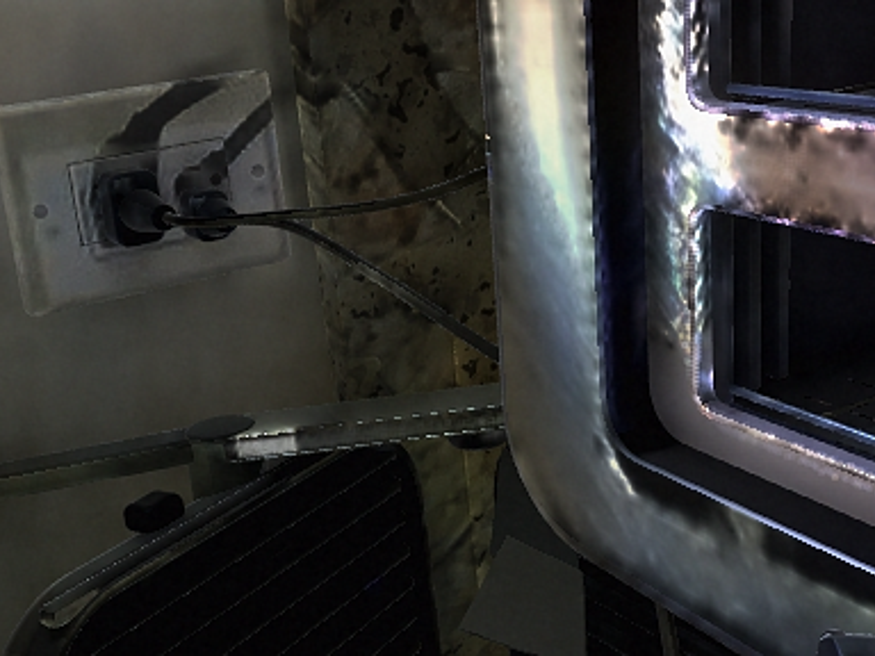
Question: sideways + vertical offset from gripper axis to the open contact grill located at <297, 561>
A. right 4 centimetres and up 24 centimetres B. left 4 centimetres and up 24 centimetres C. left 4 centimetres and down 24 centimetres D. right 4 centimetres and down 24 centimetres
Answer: C

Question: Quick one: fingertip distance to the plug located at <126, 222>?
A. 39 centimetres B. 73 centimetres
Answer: A

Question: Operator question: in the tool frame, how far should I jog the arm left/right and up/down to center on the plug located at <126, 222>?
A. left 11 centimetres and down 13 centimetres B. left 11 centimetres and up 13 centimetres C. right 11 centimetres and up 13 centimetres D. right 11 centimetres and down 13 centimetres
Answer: A

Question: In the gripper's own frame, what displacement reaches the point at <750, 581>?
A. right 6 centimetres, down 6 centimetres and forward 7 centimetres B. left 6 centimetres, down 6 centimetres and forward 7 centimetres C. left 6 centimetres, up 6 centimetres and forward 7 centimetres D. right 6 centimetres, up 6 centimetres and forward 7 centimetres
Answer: A

